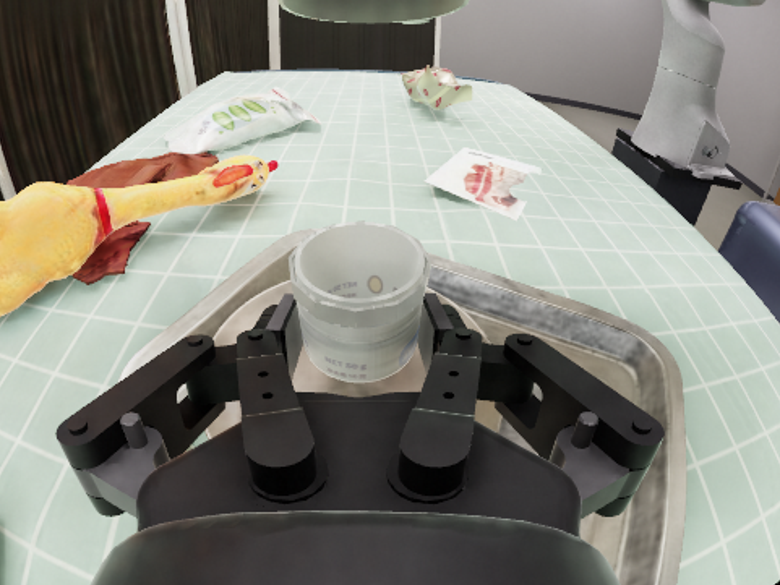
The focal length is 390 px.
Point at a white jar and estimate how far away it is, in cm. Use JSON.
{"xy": [370, 326], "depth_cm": 12.2}
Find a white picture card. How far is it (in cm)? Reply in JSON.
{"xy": [471, 175], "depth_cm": 36.3}
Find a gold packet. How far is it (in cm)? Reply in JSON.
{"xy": [445, 88], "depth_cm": 51.0}
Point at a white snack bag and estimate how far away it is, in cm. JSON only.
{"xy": [255, 115], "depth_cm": 42.7}
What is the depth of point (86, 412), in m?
0.068
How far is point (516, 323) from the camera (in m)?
0.205
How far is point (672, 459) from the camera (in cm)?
11.1
